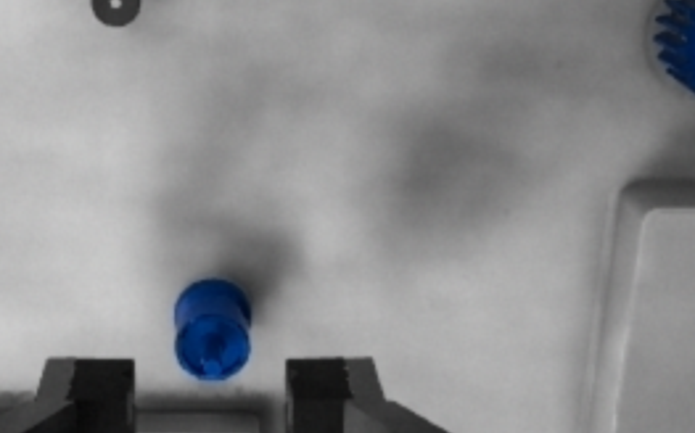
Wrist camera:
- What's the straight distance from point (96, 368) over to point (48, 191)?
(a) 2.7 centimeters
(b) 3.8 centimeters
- (b)
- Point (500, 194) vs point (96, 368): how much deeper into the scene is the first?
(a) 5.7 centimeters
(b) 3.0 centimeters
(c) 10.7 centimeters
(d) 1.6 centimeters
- (b)
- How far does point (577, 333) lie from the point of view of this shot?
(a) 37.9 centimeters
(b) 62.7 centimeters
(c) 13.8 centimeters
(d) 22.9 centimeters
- (d)
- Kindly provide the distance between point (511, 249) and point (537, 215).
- 0.8 centimeters
